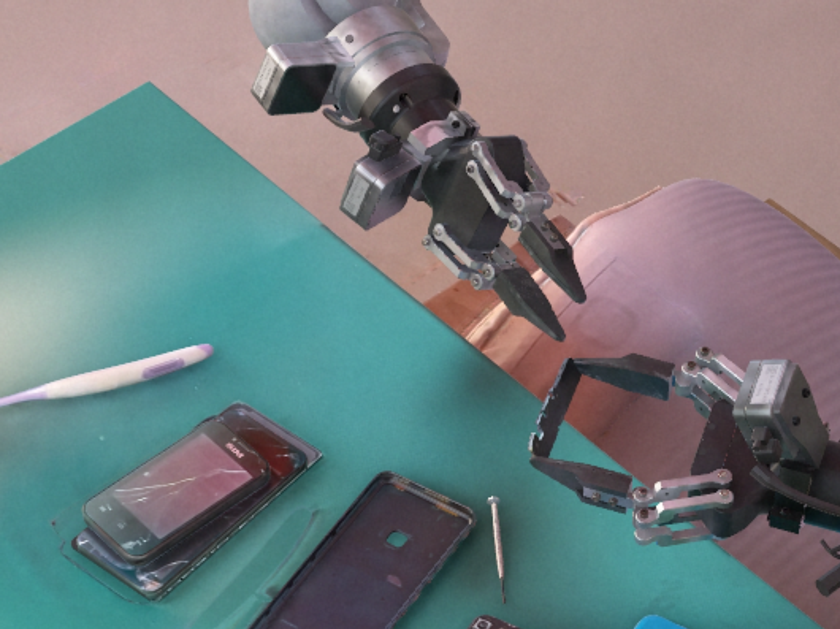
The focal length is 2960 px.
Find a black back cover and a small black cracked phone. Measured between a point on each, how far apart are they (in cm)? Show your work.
Black back cover: at (358, 580), depth: about 190.1 cm
Small black cracked phone: at (232, 471), depth: about 193.2 cm
Gap in the image plane: about 10.9 cm
Depth gap = 193.2 - 190.1 = 3.1 cm
Distance = sqrt(gap in the image plane^2 + depth gap^2) = sqrt(10.9^2 + 3.1^2) = 11.3 cm
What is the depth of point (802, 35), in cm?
346.2
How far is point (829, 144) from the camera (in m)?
3.33
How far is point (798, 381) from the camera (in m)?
1.62
